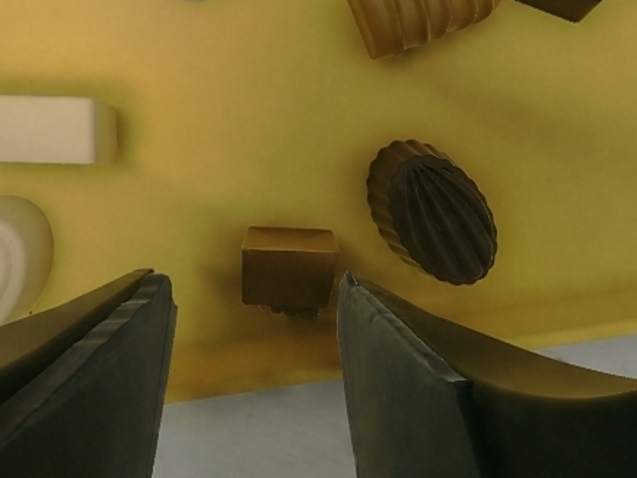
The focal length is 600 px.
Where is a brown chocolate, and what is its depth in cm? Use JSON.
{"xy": [303, 280], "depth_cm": 12.9}
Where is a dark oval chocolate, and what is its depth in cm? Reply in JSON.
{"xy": [400, 178], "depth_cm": 13.3}
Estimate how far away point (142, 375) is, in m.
0.096
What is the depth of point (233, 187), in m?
0.150
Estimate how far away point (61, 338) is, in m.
0.071
